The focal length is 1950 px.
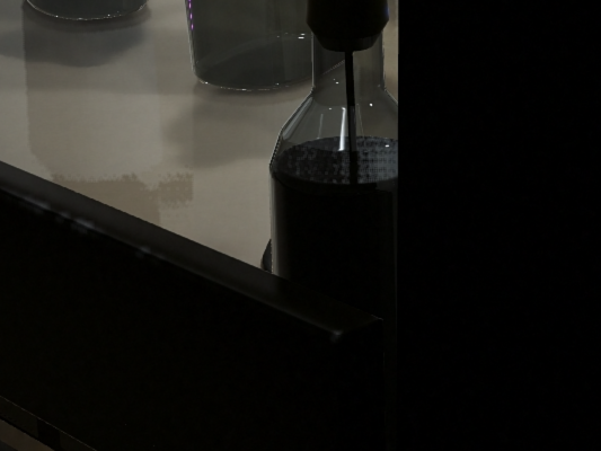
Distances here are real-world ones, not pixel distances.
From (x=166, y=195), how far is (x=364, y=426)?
43.8cm

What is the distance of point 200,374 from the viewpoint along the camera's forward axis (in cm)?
75.5

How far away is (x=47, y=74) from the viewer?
1.353 metres

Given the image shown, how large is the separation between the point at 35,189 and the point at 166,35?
619 millimetres

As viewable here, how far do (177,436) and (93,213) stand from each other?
0.100 meters

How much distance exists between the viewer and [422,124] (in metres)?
0.651

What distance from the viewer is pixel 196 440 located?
769 mm

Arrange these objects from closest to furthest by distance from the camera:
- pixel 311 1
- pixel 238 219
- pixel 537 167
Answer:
pixel 537 167, pixel 311 1, pixel 238 219

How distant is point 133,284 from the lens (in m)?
0.773

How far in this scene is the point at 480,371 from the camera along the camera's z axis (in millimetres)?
658

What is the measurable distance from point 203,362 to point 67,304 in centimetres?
9.2

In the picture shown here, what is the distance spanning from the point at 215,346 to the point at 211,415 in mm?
32

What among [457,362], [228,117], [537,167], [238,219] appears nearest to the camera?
[537,167]

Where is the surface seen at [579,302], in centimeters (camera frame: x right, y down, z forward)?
(8.8, 2.4, 61.6)

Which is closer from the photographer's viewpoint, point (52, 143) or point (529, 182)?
point (529, 182)

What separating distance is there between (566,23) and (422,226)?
102 millimetres

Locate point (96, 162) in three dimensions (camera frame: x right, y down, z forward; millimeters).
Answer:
(-124, -38, 1178)

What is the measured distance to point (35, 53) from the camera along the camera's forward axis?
1.404 meters

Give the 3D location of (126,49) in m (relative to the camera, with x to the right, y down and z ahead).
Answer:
(-0.126, -0.128, 1.408)

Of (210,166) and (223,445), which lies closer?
(223,445)

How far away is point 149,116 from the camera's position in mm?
1259

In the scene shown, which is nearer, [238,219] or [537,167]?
[537,167]

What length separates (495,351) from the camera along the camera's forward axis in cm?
65.0
